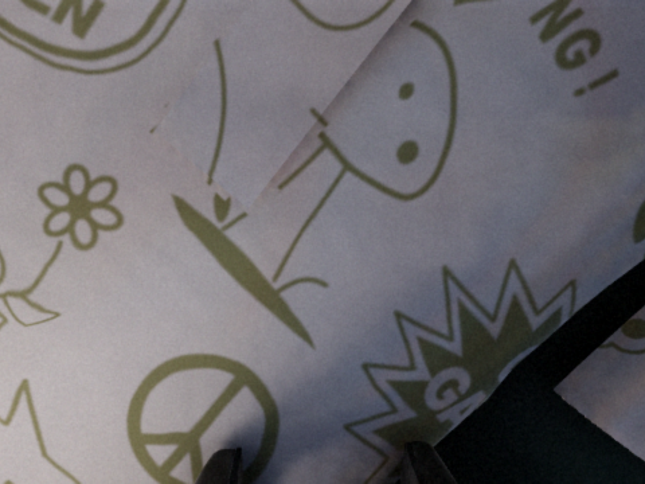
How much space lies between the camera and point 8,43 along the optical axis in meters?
0.084

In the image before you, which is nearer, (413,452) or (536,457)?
(413,452)

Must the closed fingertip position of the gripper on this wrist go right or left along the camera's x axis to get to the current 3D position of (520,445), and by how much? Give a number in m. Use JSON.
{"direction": "right", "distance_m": 0.045}

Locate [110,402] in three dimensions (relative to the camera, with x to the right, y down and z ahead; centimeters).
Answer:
(-3.9, 3.0, 9.7)

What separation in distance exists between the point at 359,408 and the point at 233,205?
1.67 inches

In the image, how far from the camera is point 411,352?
9.2 cm

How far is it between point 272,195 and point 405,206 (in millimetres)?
22

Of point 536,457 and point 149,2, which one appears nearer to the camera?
point 149,2

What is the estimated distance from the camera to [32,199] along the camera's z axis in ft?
0.297

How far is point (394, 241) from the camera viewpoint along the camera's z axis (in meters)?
0.089

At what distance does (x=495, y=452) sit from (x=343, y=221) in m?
0.069

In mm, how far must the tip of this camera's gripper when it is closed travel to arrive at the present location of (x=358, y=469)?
7

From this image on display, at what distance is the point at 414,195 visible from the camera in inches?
3.43

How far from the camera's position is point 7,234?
92 mm

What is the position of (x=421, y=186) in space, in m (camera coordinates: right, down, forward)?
(0.016, -0.009, 0.087)

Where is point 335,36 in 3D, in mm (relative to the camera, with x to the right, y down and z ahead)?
(2, -32, 83)

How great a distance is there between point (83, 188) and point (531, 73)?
0.076 meters

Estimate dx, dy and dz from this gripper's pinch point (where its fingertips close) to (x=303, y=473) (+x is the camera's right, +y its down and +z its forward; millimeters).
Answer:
(-3, 0, 0)

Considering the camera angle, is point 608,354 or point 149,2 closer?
point 149,2

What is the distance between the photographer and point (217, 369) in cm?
9.5

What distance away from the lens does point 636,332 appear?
10.3cm

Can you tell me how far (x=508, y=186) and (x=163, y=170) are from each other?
0.188 ft

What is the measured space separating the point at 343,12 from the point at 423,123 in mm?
21

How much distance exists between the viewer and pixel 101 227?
0.091 meters
